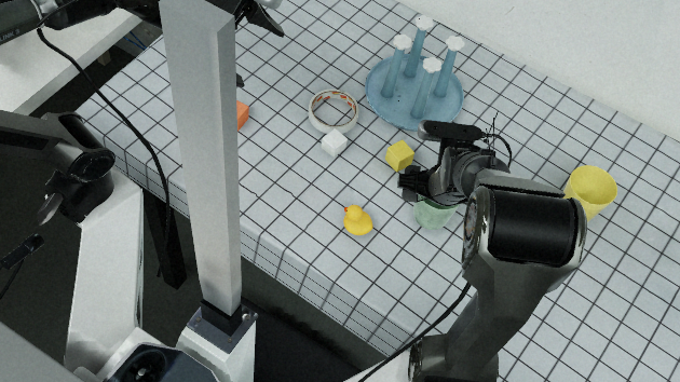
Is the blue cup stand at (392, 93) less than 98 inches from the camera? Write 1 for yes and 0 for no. 1
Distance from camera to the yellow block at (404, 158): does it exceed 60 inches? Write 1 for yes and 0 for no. 0
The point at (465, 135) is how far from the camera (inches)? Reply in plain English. Depth: 39.2 inches.
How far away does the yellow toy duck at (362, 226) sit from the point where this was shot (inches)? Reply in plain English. The camera is 43.6 inches from the yellow toy duck at (362, 226).
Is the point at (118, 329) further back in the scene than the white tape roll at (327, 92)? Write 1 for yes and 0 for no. 0
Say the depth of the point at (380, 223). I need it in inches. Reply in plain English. 44.8 inches, roughly.
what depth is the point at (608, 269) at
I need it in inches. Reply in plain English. 44.6 inches from the camera.
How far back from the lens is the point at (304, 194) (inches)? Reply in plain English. It's about 45.4 inches away.
